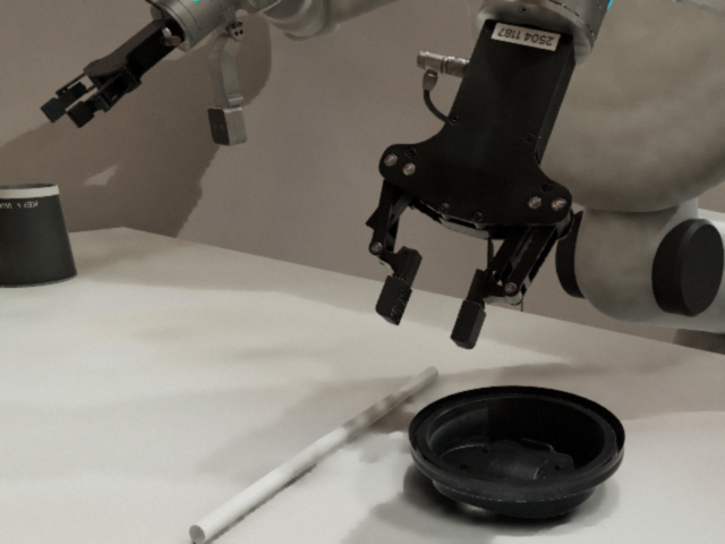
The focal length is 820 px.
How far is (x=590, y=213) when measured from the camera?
35.02 inches

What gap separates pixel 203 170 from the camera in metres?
1.24

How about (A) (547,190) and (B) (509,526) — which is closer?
(B) (509,526)

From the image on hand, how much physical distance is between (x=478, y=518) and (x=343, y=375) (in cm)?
18.8

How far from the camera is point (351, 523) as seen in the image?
31.9 centimetres

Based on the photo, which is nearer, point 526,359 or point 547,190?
point 547,190

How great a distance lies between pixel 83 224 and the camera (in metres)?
1.13

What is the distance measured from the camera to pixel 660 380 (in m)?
0.48

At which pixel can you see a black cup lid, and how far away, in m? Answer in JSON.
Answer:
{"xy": [487, 434], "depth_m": 0.386}

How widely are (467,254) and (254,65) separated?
609mm

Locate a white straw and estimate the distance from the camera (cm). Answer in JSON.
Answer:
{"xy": [201, 533], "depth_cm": 31.0}

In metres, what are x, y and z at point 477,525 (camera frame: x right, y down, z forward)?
(0.044, 0.098, 0.316)

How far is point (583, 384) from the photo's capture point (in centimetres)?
47.3

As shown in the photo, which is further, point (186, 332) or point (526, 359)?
point (186, 332)

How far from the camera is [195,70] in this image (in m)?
1.21

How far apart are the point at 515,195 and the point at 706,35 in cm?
46.1

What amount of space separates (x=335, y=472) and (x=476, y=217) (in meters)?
0.13

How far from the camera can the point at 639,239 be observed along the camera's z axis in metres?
0.85

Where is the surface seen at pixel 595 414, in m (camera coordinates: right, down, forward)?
(0.103, 0.063, 0.361)
